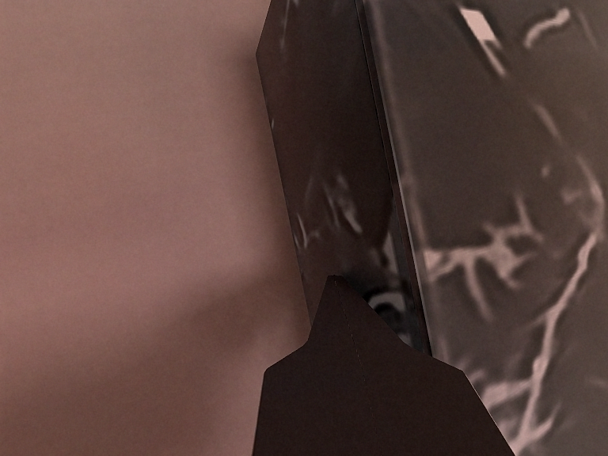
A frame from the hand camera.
### Next: the point at (273,117) or the point at (416,210), which is closer to the camera?
the point at (416,210)

### Depth comparison between the point at (290,161) and the point at (356,91): which is farther?
the point at (290,161)

### Range to the point at (586,180)?
approximately 6.0 centimeters

### Tell me the distance between the camera and the point at (567,415).
approximately 5.4 centimeters

### Estimate the camera's range to the point at (579,19).
approximately 6.3 centimeters

### What's the distance between the point at (567,415) and the point at (416,210)?
approximately 5.3 centimeters

